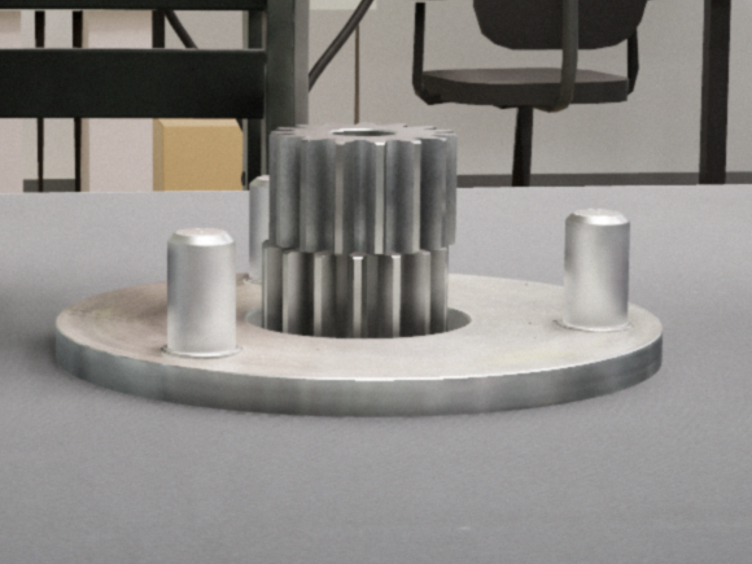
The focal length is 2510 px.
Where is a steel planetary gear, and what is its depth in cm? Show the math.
Pixel: (384, 174)
Opposite edges: (268, 188), (456, 188)
Apparent size = 456 − 268 = 188 px
Physical size ≈ 4.2 cm
Depth = focal length × physical size / apparent size = 2510 × 4.2 / 188 = 56.1 cm
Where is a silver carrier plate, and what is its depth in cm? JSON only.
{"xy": [552, 361], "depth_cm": 52.2}
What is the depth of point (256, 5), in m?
1.145
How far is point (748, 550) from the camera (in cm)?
40.8
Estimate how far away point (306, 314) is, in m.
0.558
